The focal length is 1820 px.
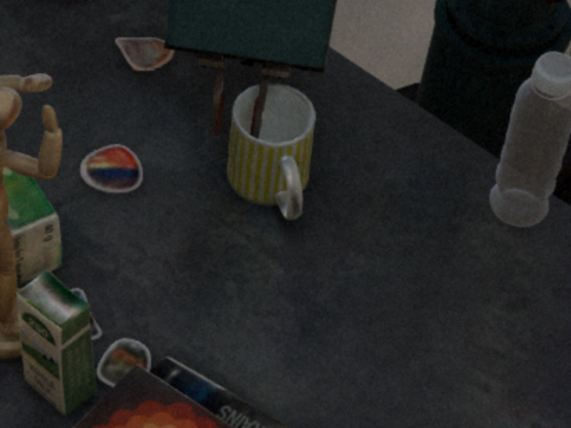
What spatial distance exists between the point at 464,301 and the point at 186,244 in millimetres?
269

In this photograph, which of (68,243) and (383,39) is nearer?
(68,243)

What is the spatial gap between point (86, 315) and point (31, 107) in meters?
0.372

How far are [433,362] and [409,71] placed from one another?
4.335ft

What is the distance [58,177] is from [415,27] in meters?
1.331

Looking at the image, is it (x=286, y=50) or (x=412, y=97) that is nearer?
(x=286, y=50)

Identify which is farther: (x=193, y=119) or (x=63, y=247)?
(x=193, y=119)

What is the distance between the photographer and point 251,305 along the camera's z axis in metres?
1.692

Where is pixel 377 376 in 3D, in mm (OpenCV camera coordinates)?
(84, 147, 1652)

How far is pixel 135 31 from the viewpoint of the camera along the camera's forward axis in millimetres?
1905

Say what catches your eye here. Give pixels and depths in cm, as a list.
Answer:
- yellow striped mug (279,164): 171.0 cm
- translucent water bottle (524,194): 173.6 cm

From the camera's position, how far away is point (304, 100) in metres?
1.735

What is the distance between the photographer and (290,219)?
172.6 cm

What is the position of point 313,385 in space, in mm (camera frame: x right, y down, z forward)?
(26, 155, 1640)

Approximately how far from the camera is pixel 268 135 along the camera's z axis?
1.796m

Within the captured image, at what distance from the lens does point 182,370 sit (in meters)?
1.605

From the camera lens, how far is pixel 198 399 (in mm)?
1587

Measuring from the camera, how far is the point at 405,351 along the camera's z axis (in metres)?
1.672
